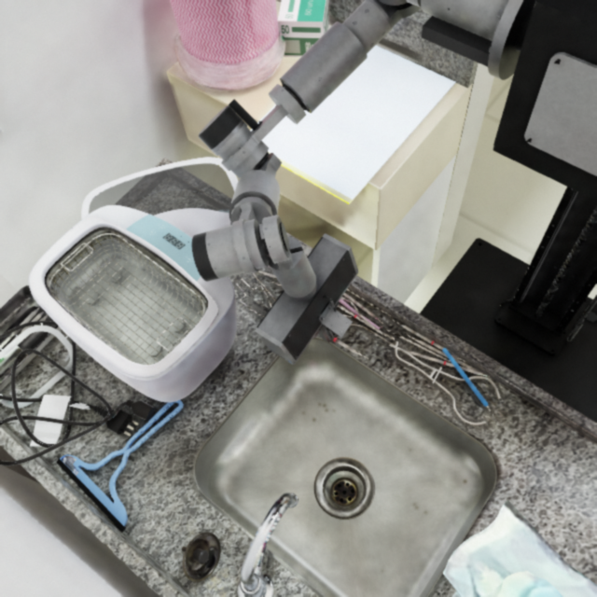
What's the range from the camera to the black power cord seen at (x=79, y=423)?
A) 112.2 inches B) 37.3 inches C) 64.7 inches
B)
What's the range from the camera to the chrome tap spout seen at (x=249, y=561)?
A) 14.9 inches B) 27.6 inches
B)
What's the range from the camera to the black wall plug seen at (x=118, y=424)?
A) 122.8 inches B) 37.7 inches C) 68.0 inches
B)
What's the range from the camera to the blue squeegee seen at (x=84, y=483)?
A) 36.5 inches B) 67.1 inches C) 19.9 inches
A)
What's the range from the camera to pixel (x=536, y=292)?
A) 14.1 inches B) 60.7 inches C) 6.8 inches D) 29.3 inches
B)
